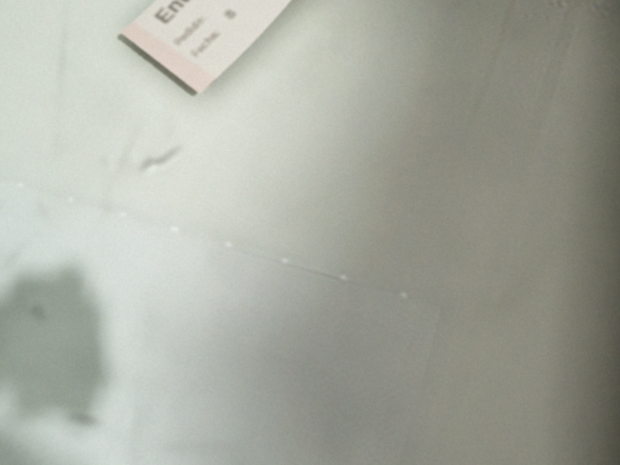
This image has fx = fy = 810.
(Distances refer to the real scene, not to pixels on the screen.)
Distance between pixel (x=178, y=70) and pixel (x=208, y=86) please
A rough figure will do. -> It comes to 1 centimetre.
What's the distance between pixel (x=258, y=6) and the delivery slip located at (x=201, y=30)? A rough figure will do. -> About 2 centimetres.
Pixel (x=208, y=86) is less than 10 centimetres from camera, true? -> No.
Find the depth of pixel (x=178, y=70). A rough figure will do. -> Depth: 26 centimetres.
Give me the depth of the delivery slip located at (x=201, y=30). A rough figure will do. -> The depth is 26 centimetres.
Estimate the camera's range to pixel (x=240, y=5). A rough figure will do. -> About 27 centimetres from the camera.
Say the depth of pixel (x=230, y=44). A rough figure will do. -> Estimated at 26 centimetres.
